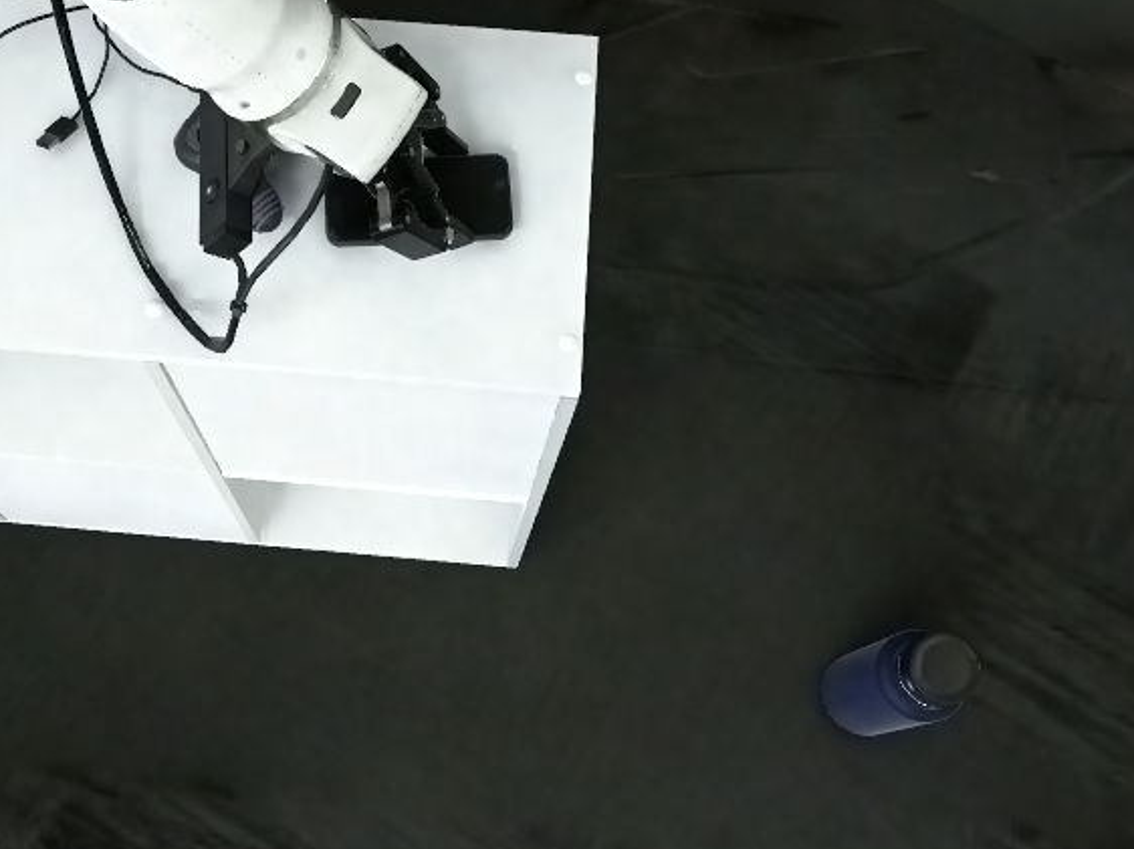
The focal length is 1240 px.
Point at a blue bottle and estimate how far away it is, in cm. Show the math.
Pixel: (939, 664)
Opposite edges: (889, 636), (912, 725)
Size in pixels = sqrt((912 - 889)^2 + (725 - 636)^2) = 92 px
Physical size: about 8.8 cm
Distance = focal length * physical size / size in pixels = 1240 * 8.8 / 92 = 118.6 cm
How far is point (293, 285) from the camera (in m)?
0.895
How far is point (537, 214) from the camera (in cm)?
91.3
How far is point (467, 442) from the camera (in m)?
1.007
